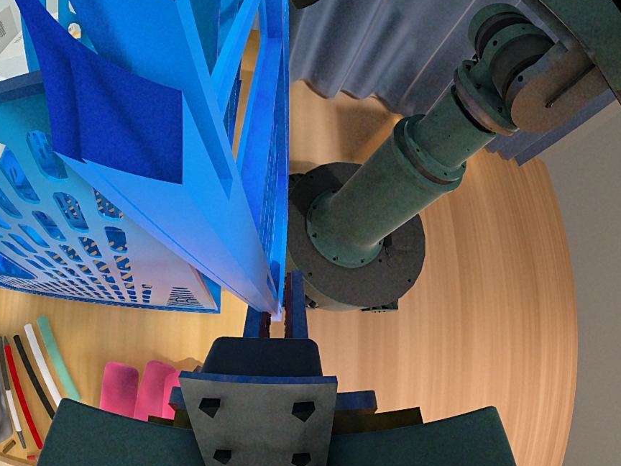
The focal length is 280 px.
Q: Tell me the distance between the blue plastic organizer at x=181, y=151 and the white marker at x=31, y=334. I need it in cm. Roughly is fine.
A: around 35 cm
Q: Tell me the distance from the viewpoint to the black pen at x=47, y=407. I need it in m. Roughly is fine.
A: around 0.16 m
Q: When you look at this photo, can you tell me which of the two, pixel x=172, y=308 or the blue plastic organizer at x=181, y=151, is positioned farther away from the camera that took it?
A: pixel x=172, y=308
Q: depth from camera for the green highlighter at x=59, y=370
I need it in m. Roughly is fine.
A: around 0.18 m
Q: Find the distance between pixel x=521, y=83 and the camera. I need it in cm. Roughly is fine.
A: around 21 cm
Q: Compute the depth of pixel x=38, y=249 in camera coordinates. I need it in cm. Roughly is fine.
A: around 7 cm
